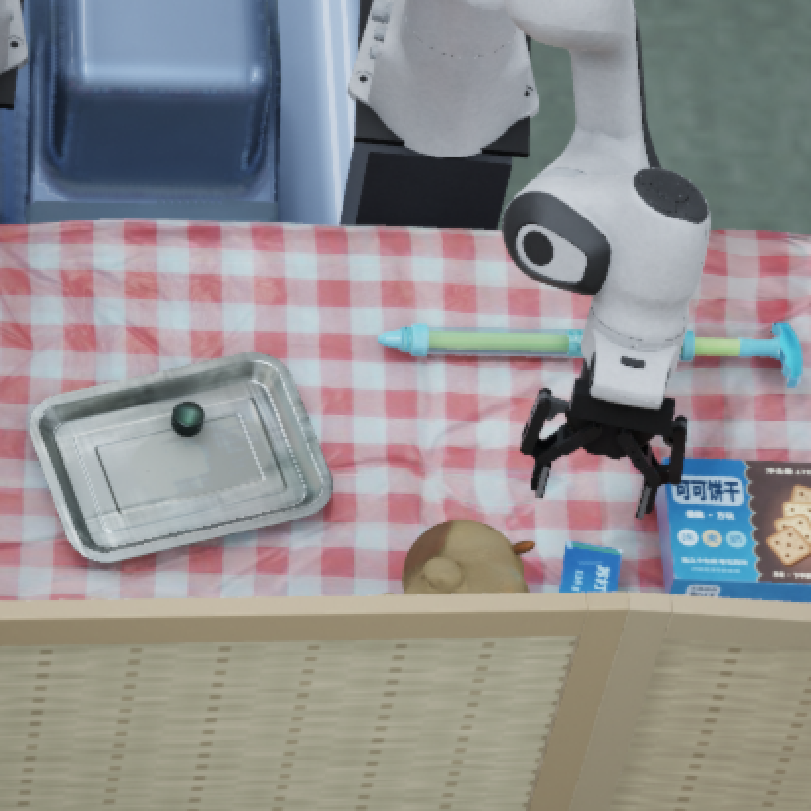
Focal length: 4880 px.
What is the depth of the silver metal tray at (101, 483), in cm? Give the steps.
Physical size ≈ 25.2 cm
Edges: (49, 486), (310, 425)
Size in pixels = √((310 - 49)² + (486 - 425)²) = 268 px
Distance from the camera = focal length · physical size / size in pixels = 4880 · 25.2 / 268 = 458.9 cm
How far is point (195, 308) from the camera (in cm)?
460.8
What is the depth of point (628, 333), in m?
4.267
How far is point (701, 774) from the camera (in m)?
3.581
